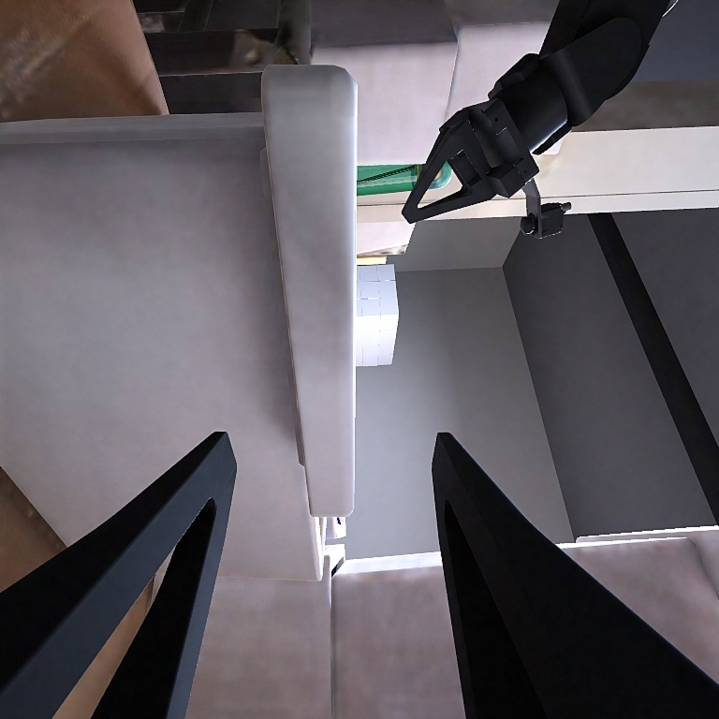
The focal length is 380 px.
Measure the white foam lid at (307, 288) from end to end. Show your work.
Actual size ≈ 11.7 cm
Edge pixels: (306, 485), (309, 64)
Apparent size = √((309 - 306)² + (485 - 64)²) = 421 px
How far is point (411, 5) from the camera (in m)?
0.504
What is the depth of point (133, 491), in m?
0.194
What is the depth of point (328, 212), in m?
0.080
